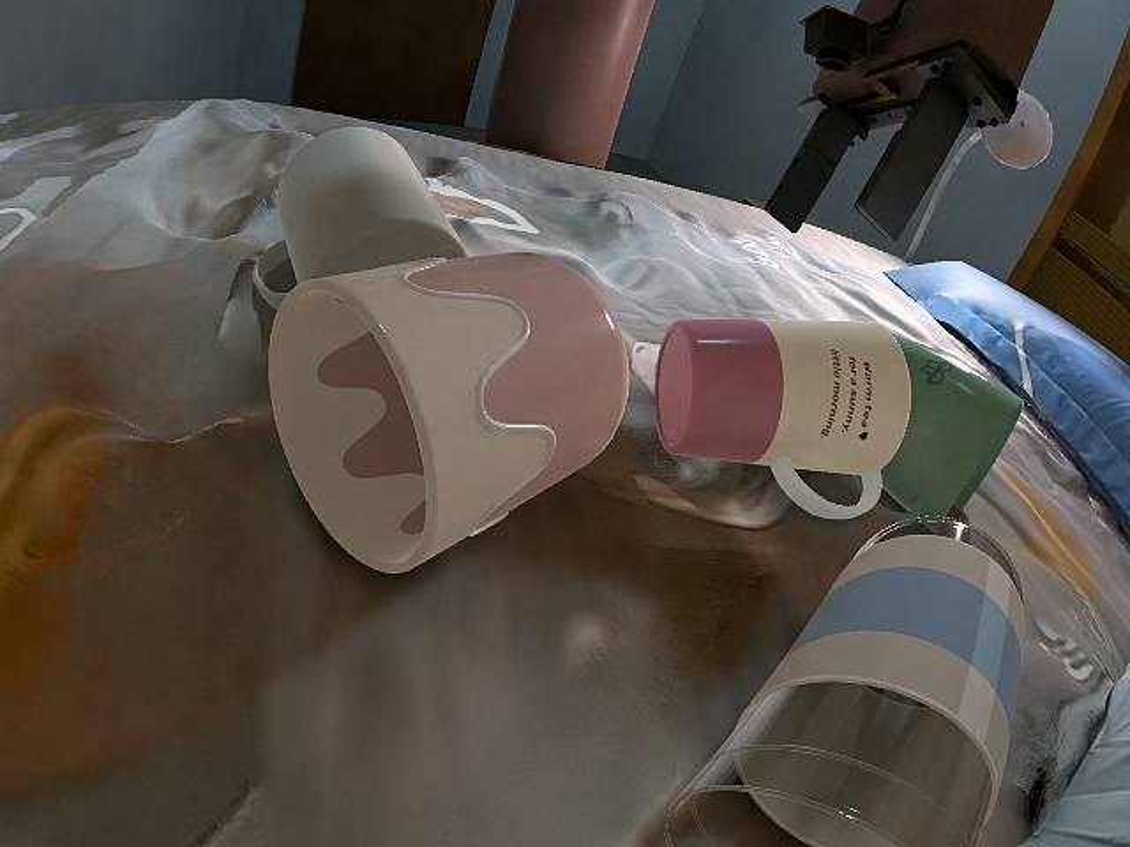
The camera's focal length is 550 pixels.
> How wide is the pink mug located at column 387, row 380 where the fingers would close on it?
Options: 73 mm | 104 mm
73 mm
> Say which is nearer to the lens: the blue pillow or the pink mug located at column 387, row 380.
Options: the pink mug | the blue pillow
the pink mug
